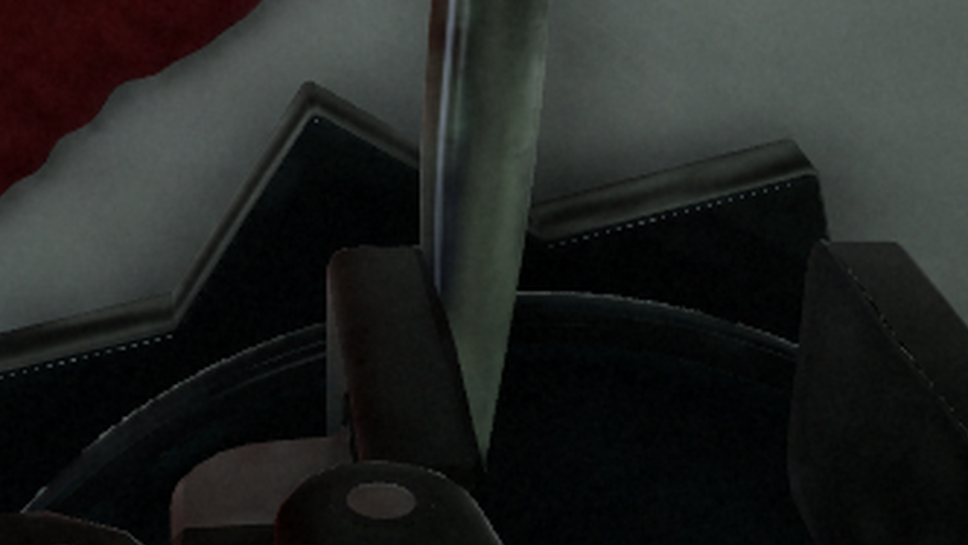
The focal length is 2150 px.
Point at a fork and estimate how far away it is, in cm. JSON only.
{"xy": [462, 56], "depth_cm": 18.8}
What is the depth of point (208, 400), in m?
0.215
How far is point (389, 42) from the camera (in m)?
0.236
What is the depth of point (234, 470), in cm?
13.6
